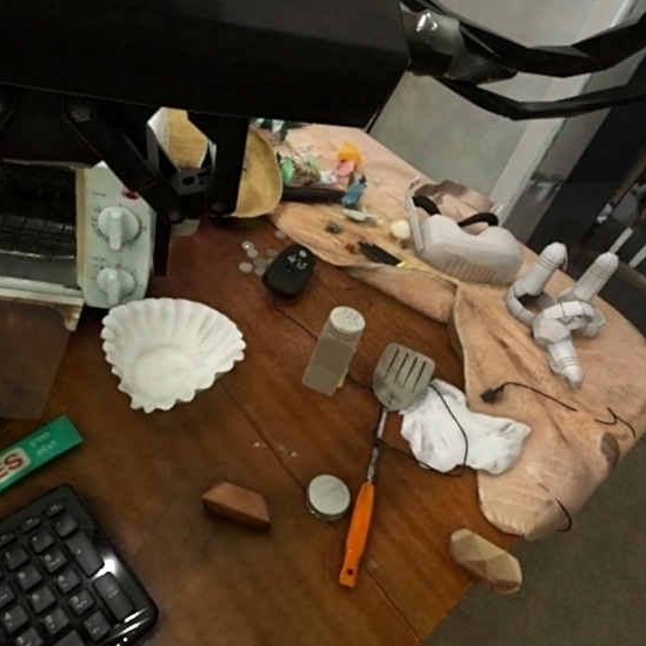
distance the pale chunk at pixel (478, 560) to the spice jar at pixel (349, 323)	26.2 cm
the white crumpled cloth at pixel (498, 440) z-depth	61.0 cm
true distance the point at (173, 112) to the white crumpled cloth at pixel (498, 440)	64.6 cm
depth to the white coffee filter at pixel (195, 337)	60.8 cm
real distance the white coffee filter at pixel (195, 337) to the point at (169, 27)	54.8 cm
